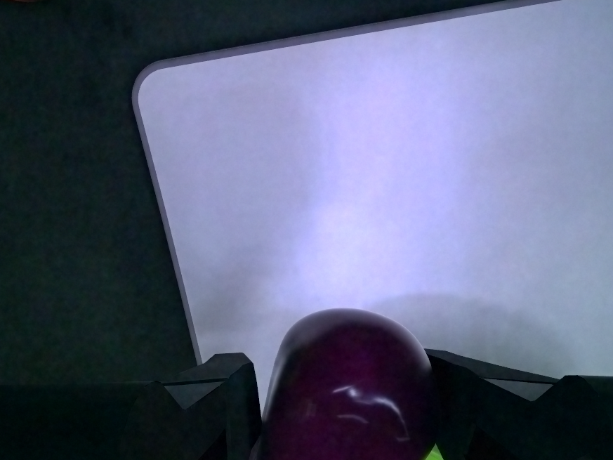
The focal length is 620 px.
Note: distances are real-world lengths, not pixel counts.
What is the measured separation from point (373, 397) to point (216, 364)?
0.116 feet

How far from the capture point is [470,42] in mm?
184

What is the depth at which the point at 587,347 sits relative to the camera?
211mm

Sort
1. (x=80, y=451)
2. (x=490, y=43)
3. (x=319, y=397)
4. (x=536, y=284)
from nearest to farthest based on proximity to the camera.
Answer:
(x=80, y=451), (x=319, y=397), (x=490, y=43), (x=536, y=284)

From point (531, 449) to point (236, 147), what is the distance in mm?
129

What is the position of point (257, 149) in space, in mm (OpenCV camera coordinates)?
(-15, -25, 192)

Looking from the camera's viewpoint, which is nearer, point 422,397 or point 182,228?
point 422,397

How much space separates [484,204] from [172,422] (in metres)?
0.139

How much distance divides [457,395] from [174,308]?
0.121 metres

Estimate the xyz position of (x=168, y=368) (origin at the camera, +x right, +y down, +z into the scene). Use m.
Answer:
(-0.050, 0.050, 0.221)

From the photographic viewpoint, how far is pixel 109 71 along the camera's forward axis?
19.3 centimetres

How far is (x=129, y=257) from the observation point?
0.210 metres

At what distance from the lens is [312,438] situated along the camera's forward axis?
0.118 m

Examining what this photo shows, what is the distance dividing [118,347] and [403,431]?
5.22 inches

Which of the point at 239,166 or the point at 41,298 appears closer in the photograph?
the point at 239,166

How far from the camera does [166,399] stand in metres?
0.083

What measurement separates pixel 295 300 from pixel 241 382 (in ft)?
0.254

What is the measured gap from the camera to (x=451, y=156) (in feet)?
0.633

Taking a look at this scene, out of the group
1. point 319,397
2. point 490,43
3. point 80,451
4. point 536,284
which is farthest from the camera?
point 536,284

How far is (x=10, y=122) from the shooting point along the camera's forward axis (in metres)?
0.198

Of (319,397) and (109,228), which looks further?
(109,228)

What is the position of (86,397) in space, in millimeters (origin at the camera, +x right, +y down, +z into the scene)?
(-26, 20, 74)

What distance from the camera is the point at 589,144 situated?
192 mm
